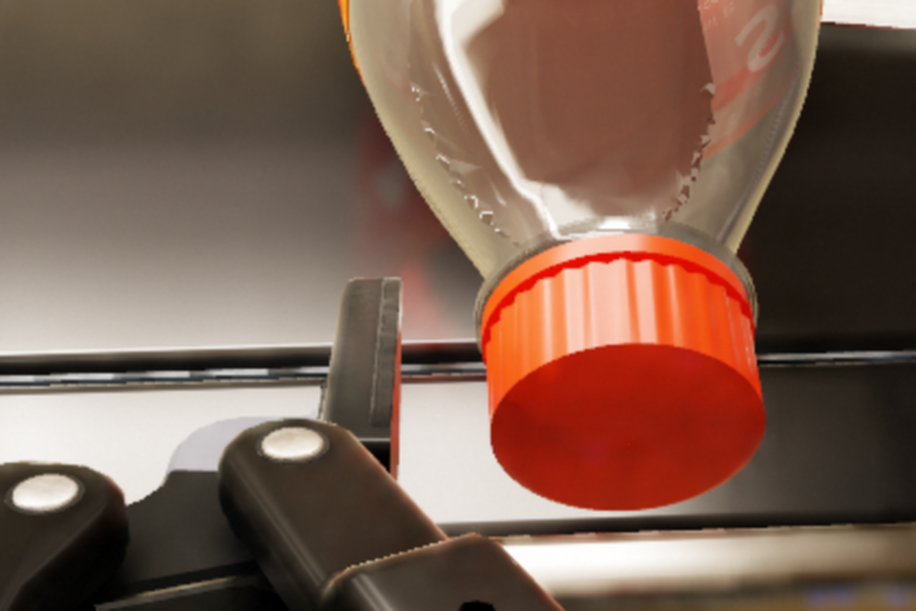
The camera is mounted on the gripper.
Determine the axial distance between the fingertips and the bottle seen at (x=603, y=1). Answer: 2.2 centimetres
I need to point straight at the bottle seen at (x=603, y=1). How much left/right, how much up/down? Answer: left by 0.8 centimetres and up by 3.4 centimetres
